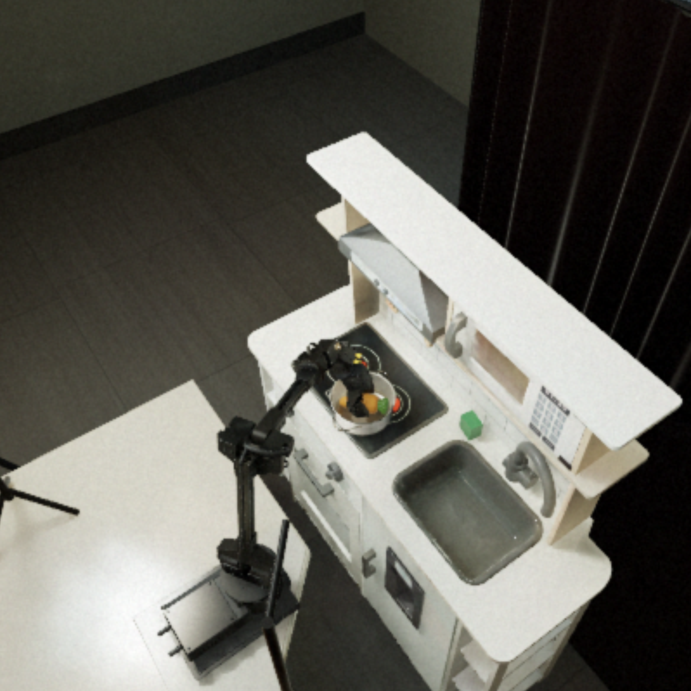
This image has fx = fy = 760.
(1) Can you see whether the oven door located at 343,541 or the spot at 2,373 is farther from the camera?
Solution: The spot at 2,373
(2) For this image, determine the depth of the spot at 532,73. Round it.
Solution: 6 ft
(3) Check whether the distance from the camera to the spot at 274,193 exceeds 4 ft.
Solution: Yep
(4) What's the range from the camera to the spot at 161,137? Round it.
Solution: 10 ft
